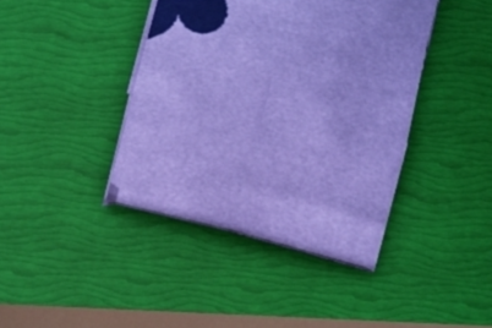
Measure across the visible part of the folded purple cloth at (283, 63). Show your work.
Real size ≈ 16.0 cm
Opposite edges: (143, 29), (416, 96)
Apparent size = sqrt((416 - 143)^2 + (96 - 29)^2) = 281 px
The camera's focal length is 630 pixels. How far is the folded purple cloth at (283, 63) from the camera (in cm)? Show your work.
Distance = focal length * real size / apparent size = 630 * 16.0 / 281 = 35.9 cm
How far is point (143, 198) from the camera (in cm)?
34.9
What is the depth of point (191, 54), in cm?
35.8
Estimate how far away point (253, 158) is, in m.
0.35
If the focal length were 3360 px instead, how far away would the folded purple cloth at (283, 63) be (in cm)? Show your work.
Distance = focal length * real size / apparent size = 3360 * 16.0 / 281 = 191.3 cm
